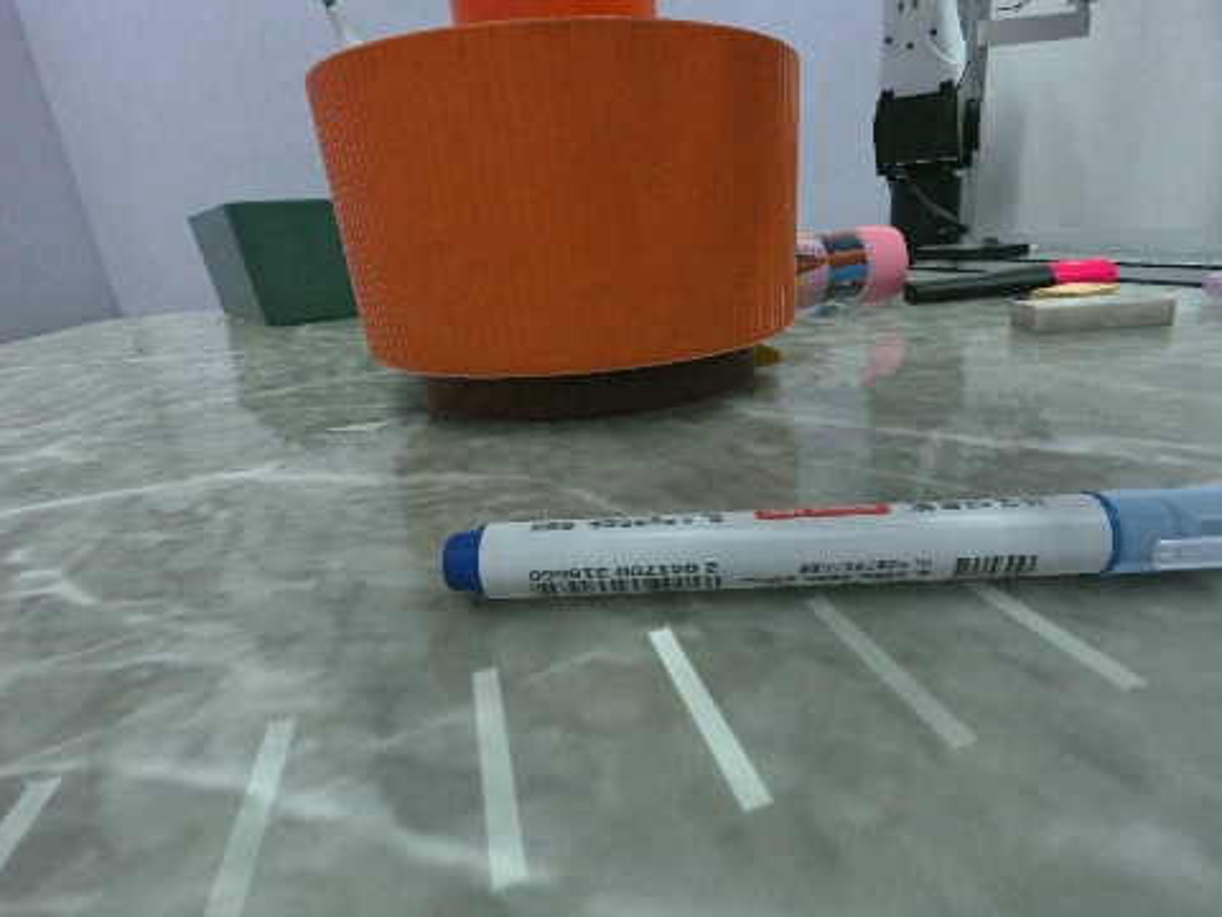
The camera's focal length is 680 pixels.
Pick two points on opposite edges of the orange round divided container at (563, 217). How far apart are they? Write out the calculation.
Real span ≈ 12.8 cm
Edges: (334, 211), (796, 211)
Span in the image = 796 - 334 = 462 px
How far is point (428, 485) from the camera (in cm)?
15.2
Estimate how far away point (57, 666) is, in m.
0.09
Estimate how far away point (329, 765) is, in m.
0.07
